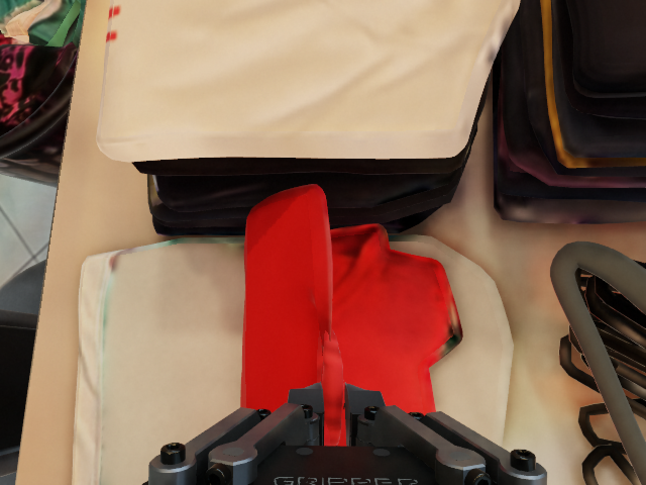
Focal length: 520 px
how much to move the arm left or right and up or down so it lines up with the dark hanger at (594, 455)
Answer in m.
0.153 right; 0.061 down

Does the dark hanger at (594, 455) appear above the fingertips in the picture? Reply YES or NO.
NO

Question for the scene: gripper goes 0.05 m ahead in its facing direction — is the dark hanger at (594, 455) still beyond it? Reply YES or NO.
YES

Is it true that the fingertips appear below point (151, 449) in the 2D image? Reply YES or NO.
NO

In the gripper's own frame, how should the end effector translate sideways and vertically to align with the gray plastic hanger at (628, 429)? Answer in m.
0.142 right; 0.026 down

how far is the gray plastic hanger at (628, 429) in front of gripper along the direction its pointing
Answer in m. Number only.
0.015

